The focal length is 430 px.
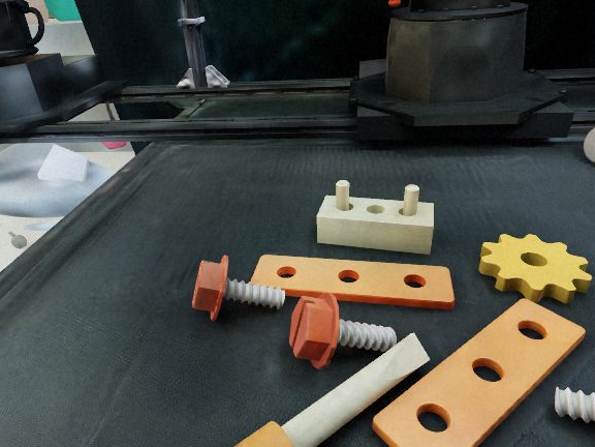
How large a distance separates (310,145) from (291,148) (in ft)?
0.068

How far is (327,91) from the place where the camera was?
599 mm

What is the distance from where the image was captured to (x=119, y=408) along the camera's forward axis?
0.182 m

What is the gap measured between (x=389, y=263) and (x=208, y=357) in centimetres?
11.5

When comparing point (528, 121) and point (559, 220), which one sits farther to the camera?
point (528, 121)

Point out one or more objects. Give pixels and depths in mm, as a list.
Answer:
- yellow gear (509, 264): 240 mm
- red headed toy bolt (309, 319): 181 mm
- short cream block (333, 221): 272 mm
- orange strip (487, 407): 170 mm

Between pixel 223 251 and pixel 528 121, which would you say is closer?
pixel 223 251

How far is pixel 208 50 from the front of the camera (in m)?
0.621

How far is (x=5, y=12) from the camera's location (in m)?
0.468

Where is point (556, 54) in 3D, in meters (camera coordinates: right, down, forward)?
(0.335, -0.219, 0.569)

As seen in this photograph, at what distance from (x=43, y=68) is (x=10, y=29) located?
51mm

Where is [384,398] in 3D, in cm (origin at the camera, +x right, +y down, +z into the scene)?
(3.7, 7.4, 18.1)

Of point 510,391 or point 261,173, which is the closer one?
point 510,391

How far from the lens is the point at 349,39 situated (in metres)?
0.602

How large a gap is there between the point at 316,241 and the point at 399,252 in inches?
2.11

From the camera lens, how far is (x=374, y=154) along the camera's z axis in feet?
1.342

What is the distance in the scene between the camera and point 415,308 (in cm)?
22.7

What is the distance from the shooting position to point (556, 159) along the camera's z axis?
376 millimetres
